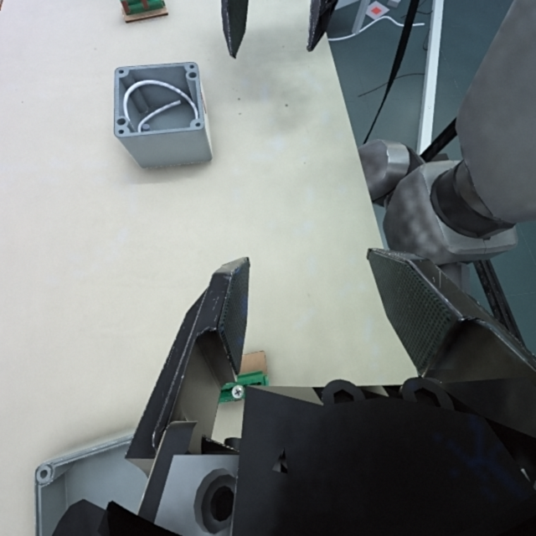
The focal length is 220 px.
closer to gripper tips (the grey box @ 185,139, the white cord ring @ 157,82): grey box
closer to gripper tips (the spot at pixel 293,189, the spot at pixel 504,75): spot at pixel 293,189
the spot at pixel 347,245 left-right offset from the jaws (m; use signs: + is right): +0.05
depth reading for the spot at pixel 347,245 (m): 0.21
